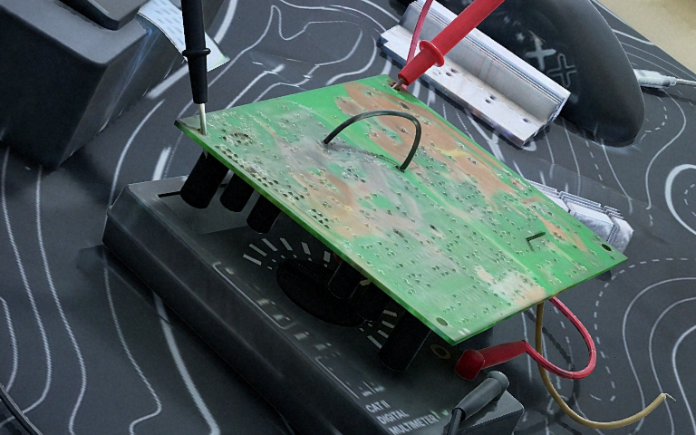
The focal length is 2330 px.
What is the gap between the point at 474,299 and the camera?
702 mm

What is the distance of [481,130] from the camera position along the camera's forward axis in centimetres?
94.6

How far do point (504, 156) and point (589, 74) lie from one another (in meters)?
0.082

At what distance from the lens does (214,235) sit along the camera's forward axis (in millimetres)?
715

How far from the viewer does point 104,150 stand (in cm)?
77.7

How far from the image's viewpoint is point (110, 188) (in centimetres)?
75.7

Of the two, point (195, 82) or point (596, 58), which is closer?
point (195, 82)

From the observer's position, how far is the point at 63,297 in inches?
27.12

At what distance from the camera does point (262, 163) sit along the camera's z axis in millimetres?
707

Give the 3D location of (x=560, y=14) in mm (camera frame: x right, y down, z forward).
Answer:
(91, -87, 999)

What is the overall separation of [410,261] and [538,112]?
28.2cm

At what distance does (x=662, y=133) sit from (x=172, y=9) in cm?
33.1

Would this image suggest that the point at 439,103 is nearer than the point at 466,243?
No

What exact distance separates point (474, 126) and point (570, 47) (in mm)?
76

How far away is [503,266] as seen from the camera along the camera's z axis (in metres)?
0.735

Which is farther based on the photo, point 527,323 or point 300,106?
point 527,323

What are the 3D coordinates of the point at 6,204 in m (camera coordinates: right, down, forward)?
(-0.105, -0.004, 0.717)
